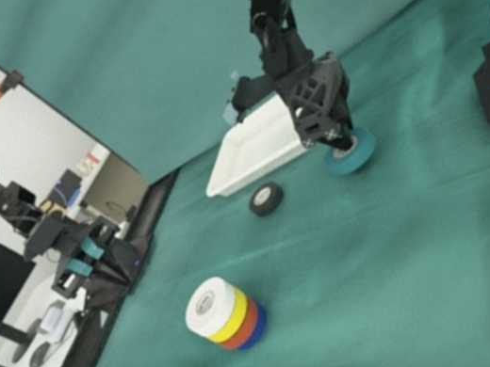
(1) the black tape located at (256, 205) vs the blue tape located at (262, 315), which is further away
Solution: black tape
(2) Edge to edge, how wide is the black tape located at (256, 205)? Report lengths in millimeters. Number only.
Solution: 65
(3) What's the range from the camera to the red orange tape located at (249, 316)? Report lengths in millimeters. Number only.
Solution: 484
